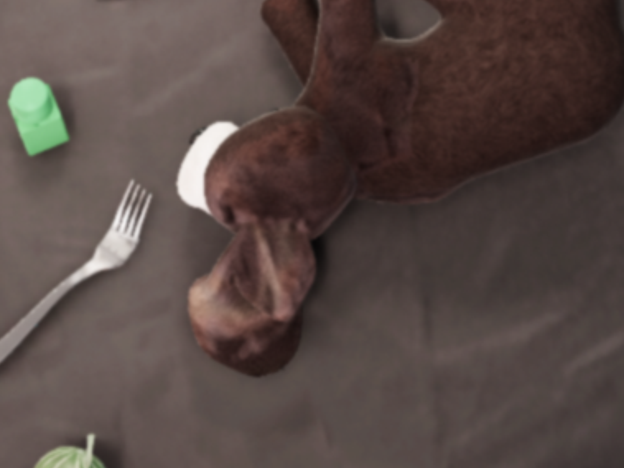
Which one is closer to the lens, the surface at [173, 94] or the dark brown plush toy at pixel [443, 99], in this image? the dark brown plush toy at pixel [443, 99]
What depth does the camera see the small green toy at pixel [46, 132] at? approx. 94.3 cm
For the log: distance between the surface at [491, 135] and the dark brown plush toy at pixel [443, 99]? approx. 3.8 cm
distance camera the surface at [102, 99] approx. 97.8 cm
The surface at [379, 308] is how far from the silver fork at pixel [116, 246]? approx. 18.2 cm
How far apart, point to point, are the surface at [173, 94] and the small green toy at pixel [46, 132]? approx. 9.6 cm
